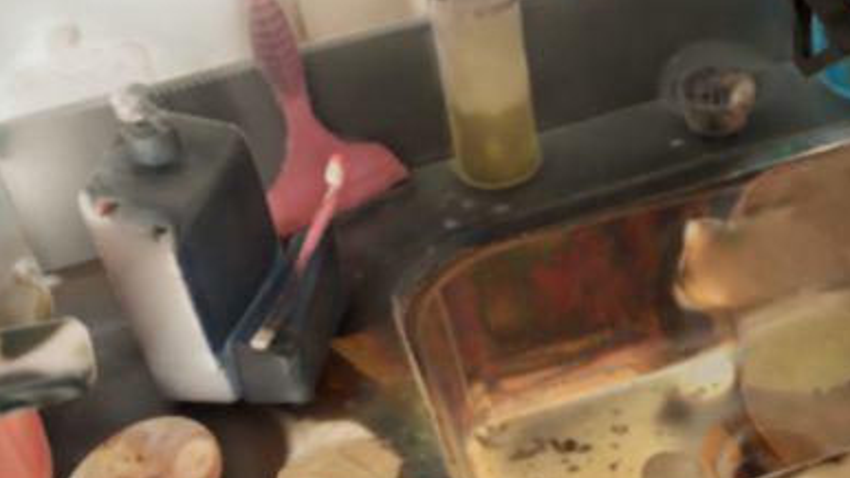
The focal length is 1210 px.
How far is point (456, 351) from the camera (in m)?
0.858
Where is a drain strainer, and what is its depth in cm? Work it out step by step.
Pixel: (712, 87)
Edges: (676, 102), (753, 102)
Size in pixels = 753 - 676 = 77 px
Actual size ≈ 5.4 cm
Distance = focal length × actual size / size in pixels = 1210 × 5.4 / 77 = 84.9 cm
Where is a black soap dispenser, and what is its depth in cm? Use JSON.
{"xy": [214, 230], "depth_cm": 68.4}
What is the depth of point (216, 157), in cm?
69.6
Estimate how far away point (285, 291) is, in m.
0.715
